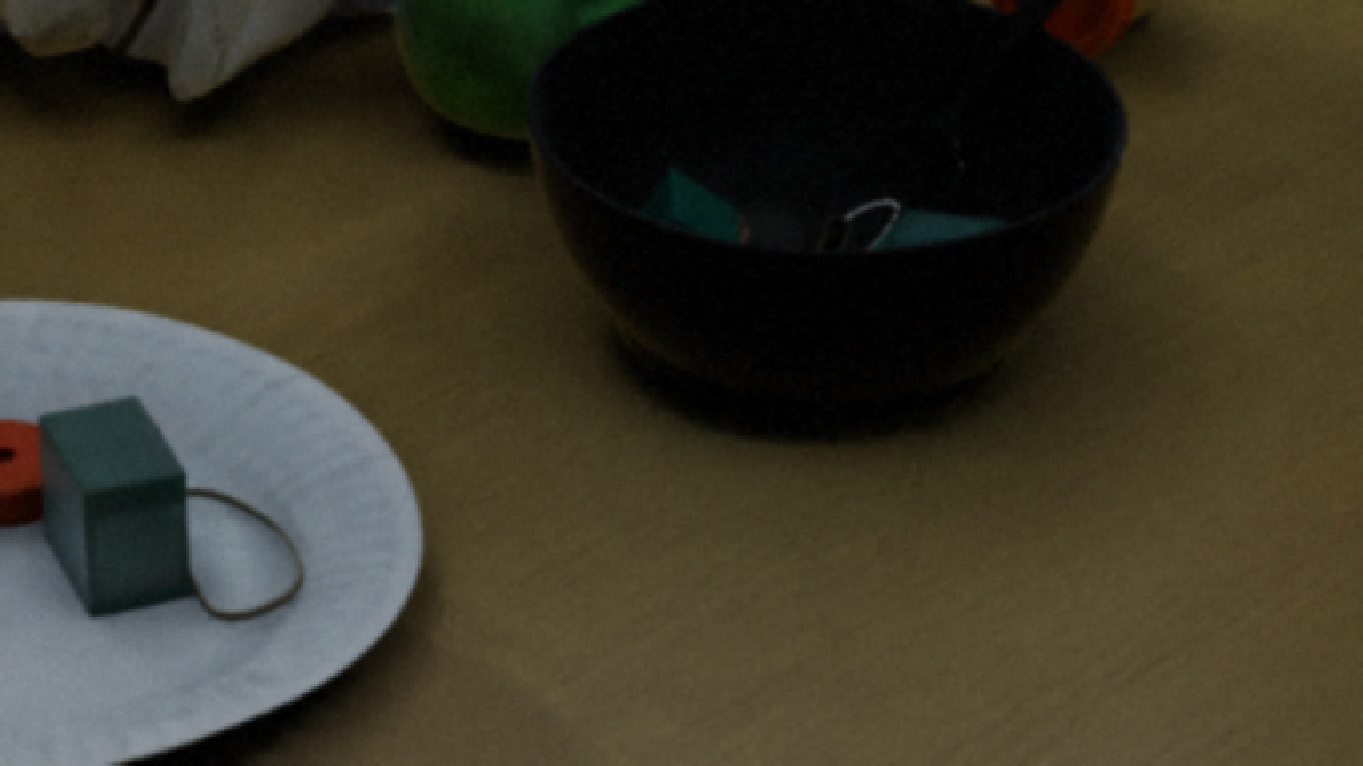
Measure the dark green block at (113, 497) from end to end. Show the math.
True size ≈ 5.5 cm
Opposite edges: (95, 404), (135, 608)
Apparent size = √((135 − 95)² + (608 − 404)²) = 208 px
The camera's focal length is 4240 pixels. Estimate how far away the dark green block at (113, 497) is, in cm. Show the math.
Distance = focal length × true size ÷ apparent size = 4240 × 5.5 ÷ 208 = 112.1 cm
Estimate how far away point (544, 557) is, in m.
1.122
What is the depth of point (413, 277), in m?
1.245
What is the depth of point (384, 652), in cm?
108.2
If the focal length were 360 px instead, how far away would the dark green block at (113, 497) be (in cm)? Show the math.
Distance = focal length × true size ÷ apparent size = 360 × 5.5 ÷ 208 = 9.5 cm
